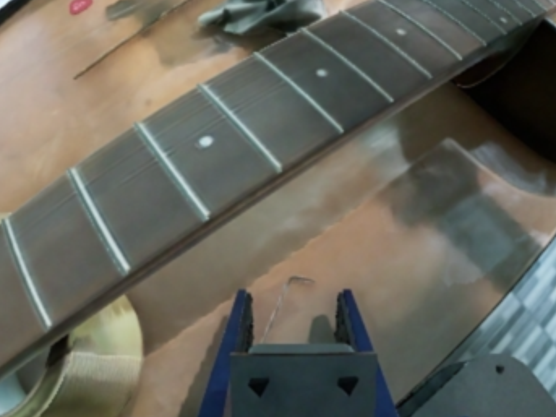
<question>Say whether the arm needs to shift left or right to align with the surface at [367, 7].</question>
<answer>Confirmed: right.</answer>
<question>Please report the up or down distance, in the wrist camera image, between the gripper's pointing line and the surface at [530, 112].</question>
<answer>About 9.4 cm up.</answer>
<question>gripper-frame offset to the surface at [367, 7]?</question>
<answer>You'd move 3.1 cm right, 13.7 cm up and 1.8 cm forward.</answer>
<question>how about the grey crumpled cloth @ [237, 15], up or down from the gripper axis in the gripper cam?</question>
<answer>Up from the camera's view.</answer>
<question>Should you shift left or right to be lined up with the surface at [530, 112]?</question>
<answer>Right, that's it.</answer>
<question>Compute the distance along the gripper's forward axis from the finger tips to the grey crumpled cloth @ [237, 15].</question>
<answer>14.6 cm more.</answer>
